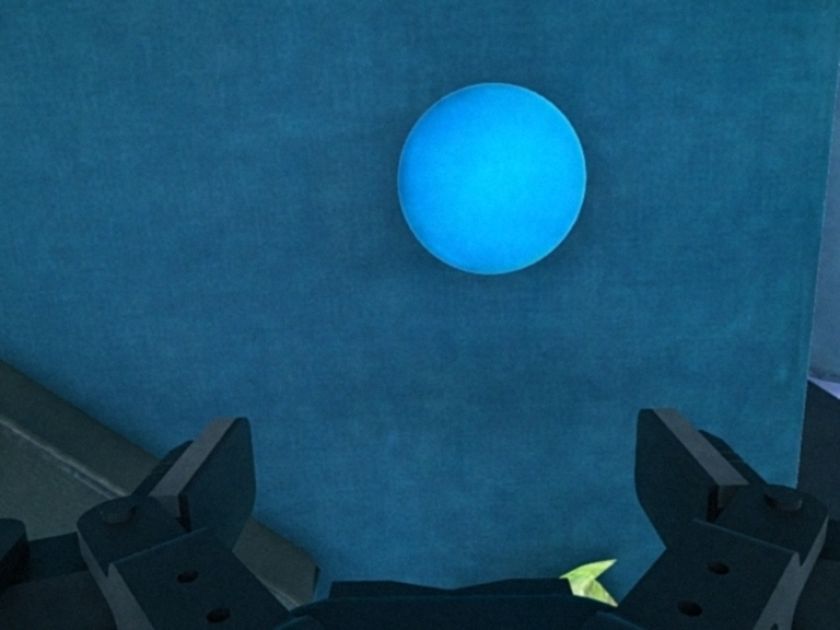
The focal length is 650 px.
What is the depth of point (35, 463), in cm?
29.8
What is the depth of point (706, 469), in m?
0.111
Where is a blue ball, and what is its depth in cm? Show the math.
Position in the image: (469, 194)
Edge pixels: (492, 83), (492, 274)
Size in pixels = 274 − 83 = 191 px
True size ≈ 6.2 cm
Distance = focal length × true size ÷ size in pixels = 650 × 6.2 ÷ 191 = 21.1 cm
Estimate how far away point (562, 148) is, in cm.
20.5
